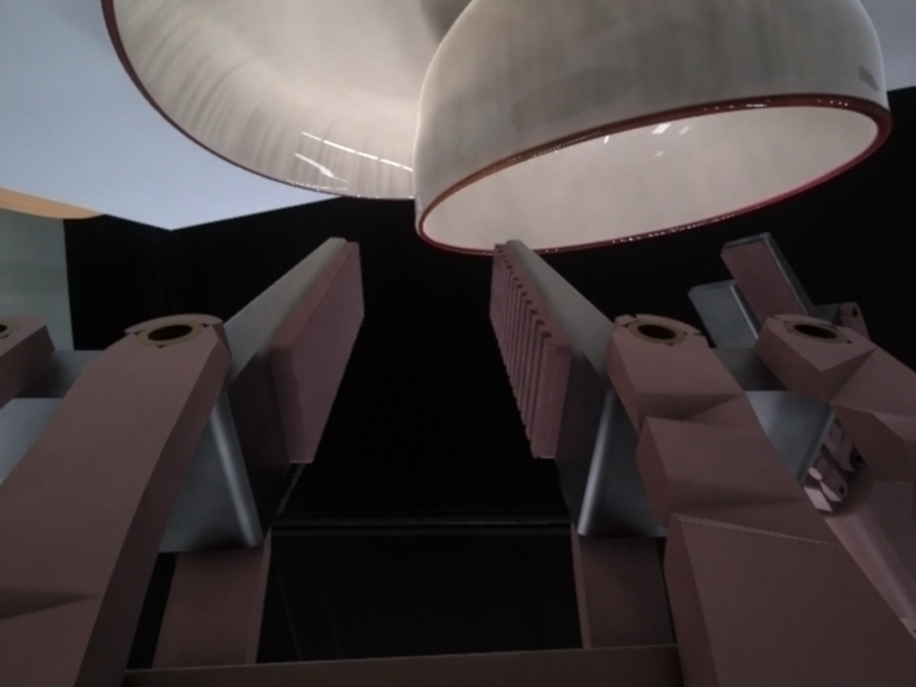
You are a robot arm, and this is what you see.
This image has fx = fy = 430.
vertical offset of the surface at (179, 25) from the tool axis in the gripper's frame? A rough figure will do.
up by 2 inches
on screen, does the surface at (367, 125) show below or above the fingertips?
above
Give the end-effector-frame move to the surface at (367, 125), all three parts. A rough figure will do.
left by 1 inch, up by 1 inch and forward by 4 inches
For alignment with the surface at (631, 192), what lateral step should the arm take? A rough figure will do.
right by 3 inches
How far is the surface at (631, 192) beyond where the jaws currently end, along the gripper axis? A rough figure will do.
approx. 3 inches
